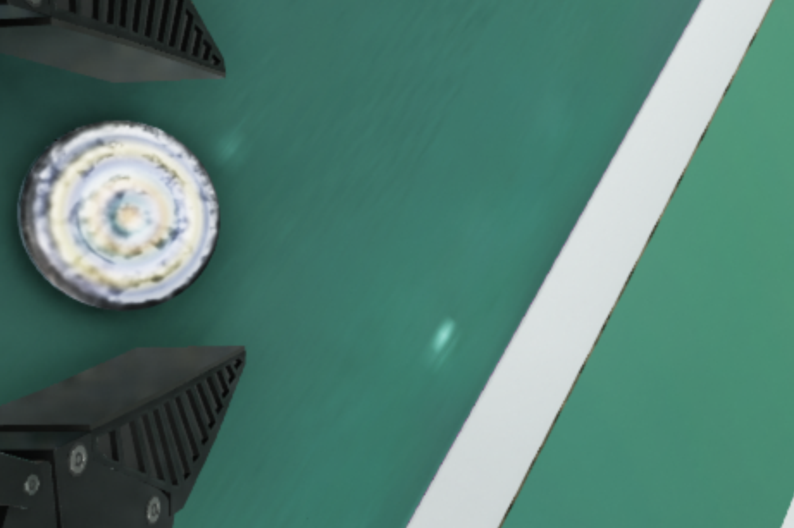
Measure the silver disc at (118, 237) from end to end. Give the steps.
Actual size ~ 4.7 cm
Opposite edges: (118, 120), (118, 310)
Apparent size = 310 - 120 = 190 px
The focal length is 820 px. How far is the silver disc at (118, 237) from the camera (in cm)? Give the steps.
Depth = focal length * actual size / apparent size = 820 * 4.7 / 190 = 20.3 cm
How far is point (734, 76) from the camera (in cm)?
38.3
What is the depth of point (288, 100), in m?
0.238
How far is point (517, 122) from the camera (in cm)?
29.7
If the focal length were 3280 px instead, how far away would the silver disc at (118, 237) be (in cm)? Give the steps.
Depth = focal length * actual size / apparent size = 3280 * 4.7 / 190 = 81.1 cm
